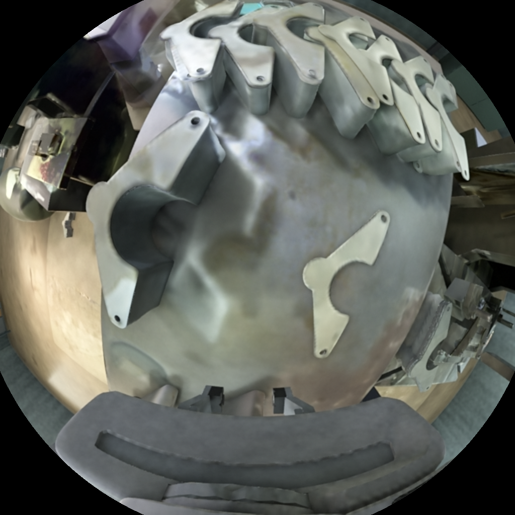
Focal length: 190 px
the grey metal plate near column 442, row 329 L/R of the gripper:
right
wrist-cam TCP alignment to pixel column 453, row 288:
right: 0.397 metres, up: 0.059 metres
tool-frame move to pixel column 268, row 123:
right: 0.020 metres, up: 0.264 metres, forward: 0.024 metres
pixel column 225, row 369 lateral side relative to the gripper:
left
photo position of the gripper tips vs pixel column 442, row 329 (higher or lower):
lower
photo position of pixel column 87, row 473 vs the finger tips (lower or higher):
lower
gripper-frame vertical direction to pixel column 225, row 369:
down
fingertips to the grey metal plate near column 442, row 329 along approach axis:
0.052 metres
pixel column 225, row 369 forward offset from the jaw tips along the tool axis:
0.091 metres
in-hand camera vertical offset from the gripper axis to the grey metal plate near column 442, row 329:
up: 0.007 metres
